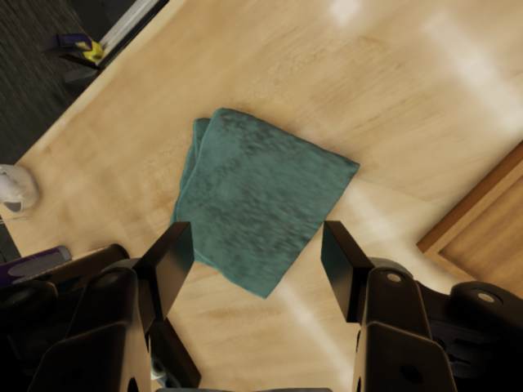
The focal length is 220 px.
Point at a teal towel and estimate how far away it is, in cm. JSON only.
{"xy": [262, 167], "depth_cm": 26.0}
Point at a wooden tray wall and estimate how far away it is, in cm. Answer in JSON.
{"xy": [475, 200], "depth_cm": 20.5}
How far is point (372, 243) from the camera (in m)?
0.260
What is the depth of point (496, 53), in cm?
19.7
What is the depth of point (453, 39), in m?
0.205
